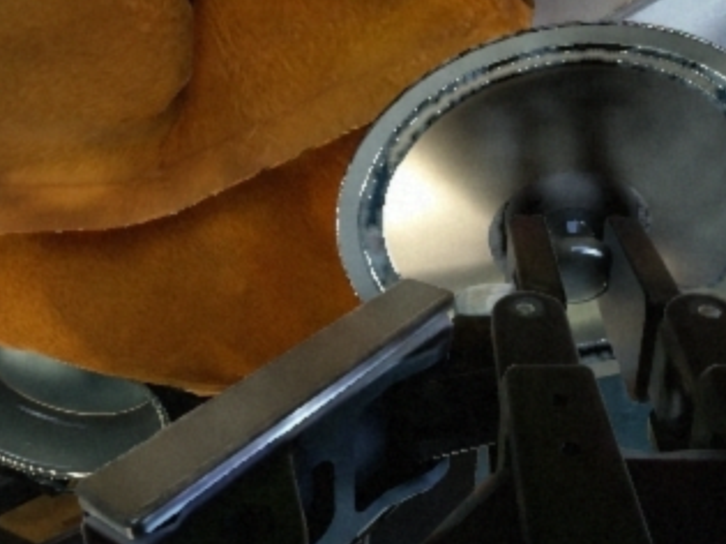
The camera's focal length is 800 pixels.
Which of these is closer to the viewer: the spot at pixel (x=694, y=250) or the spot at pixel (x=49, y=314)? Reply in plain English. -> The spot at pixel (x=694, y=250), I think.
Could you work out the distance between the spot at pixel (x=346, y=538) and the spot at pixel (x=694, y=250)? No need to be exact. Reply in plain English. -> roughly 10 cm
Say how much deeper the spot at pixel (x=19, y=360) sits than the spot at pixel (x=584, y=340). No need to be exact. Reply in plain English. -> The spot at pixel (x=19, y=360) is farther by 18 cm.
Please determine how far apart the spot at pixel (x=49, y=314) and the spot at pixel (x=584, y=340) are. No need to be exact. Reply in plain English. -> My estimate is 20 cm.
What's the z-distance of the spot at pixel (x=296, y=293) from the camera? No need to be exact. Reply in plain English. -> The spot at pixel (x=296, y=293) sits about 34 cm away.
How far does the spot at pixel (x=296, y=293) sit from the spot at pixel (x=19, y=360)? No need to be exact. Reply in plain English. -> Approximately 14 cm.
